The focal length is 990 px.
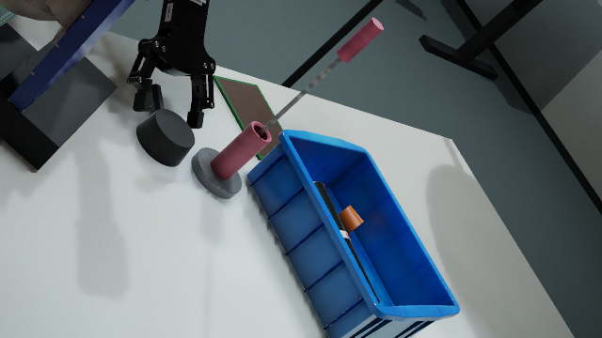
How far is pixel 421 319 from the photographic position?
1064 mm

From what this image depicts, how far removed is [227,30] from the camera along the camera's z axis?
9.713ft

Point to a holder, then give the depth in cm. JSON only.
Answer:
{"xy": [211, 171], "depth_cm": 105.7}

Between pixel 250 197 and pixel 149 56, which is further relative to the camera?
pixel 250 197

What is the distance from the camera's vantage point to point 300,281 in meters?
1.067

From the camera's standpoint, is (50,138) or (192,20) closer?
(50,138)

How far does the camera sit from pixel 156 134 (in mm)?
1008

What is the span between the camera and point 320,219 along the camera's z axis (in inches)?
41.75

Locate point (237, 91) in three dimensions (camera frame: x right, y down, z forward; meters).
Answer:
(-0.080, -0.097, 1.241)

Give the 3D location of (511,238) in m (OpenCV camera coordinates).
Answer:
(0.346, 0.115, 1.629)

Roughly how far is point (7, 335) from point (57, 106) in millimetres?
243

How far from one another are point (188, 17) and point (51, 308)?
1.278 ft

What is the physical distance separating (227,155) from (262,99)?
0.244m

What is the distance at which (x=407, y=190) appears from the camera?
1446 millimetres

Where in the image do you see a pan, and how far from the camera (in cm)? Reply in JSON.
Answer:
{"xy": [167, 144], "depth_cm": 100.8}

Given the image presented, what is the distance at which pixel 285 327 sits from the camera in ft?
3.262

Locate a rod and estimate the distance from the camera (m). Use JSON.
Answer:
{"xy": [361, 40], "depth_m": 0.972}

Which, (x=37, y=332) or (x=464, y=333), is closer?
(x=37, y=332)

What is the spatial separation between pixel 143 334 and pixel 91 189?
0.155 meters

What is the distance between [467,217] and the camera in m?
1.548
